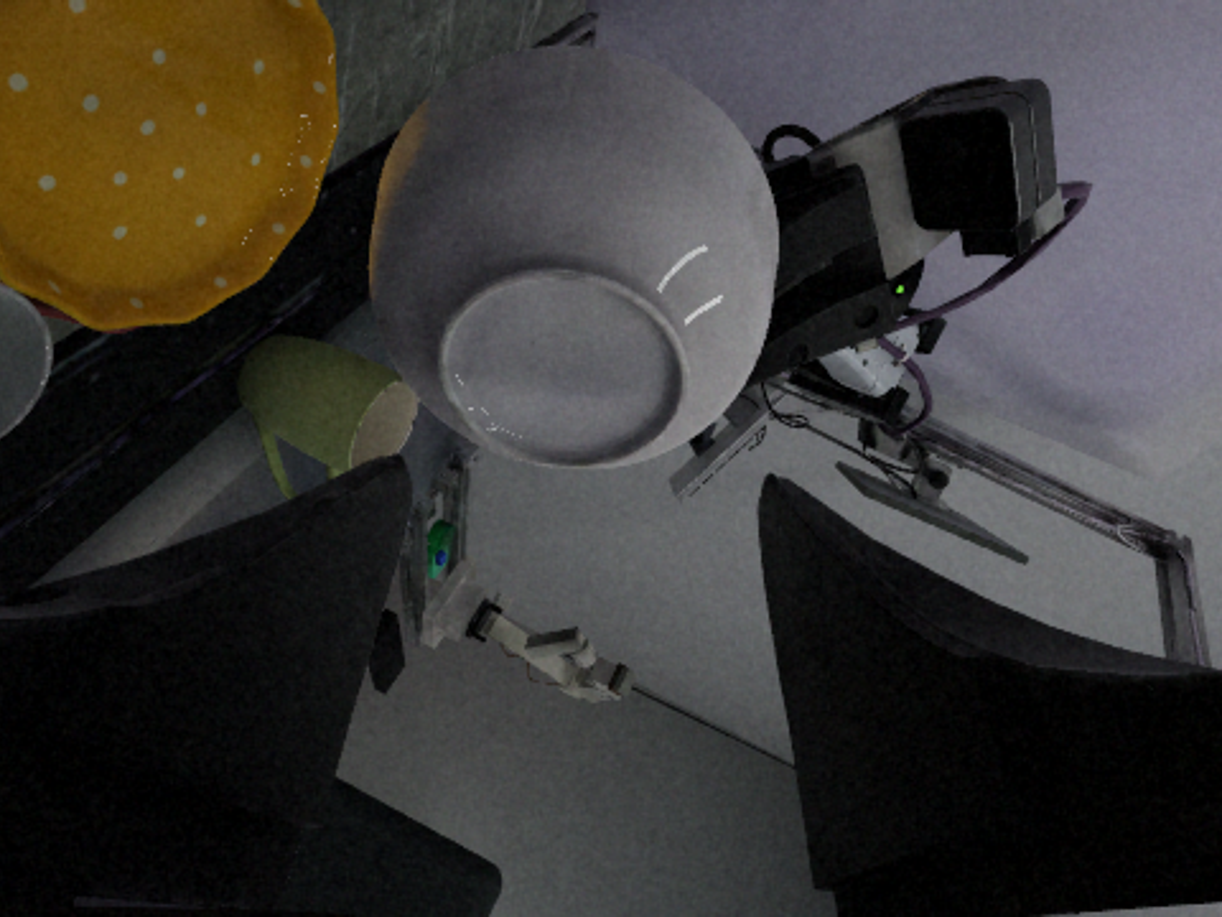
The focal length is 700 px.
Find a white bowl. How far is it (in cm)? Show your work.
Position in the image: (551, 299)
Endpoints: (574, 45), (574, 468)
Size in the image = 468 - 45 = 423 px
Real size ≈ 9.8 cm
Depth = focal length · real size / size in the image = 700 · 9.8 / 423 = 16.2 cm
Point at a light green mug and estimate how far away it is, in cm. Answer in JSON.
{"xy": [357, 421], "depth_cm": 46.6}
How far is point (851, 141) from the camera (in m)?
0.25
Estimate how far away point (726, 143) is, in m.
0.16
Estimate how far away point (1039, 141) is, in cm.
22.5
